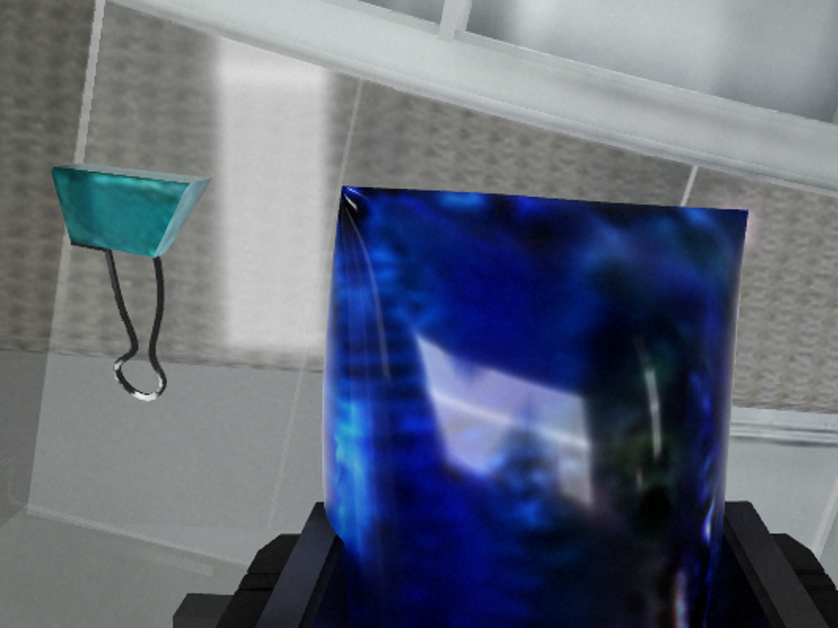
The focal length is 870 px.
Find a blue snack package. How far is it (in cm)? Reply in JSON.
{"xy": [505, 348], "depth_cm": 10.6}
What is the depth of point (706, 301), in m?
0.111
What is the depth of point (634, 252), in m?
0.112
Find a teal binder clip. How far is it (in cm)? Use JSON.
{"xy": [134, 195], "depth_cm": 18.1}
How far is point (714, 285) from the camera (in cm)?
11.3
